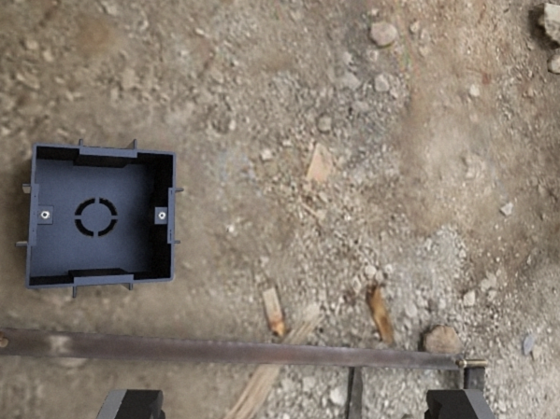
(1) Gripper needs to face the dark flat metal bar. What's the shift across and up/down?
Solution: 4 centimetres to the right and 14 centimetres down
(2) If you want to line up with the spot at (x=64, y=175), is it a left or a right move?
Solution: left
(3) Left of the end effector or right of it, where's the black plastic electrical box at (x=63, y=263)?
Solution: left
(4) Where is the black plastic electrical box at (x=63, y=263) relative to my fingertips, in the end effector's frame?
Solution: 12 centimetres to the left, 1 centimetre down and 11 centimetres forward
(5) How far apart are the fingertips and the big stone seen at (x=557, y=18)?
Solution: 42 centimetres
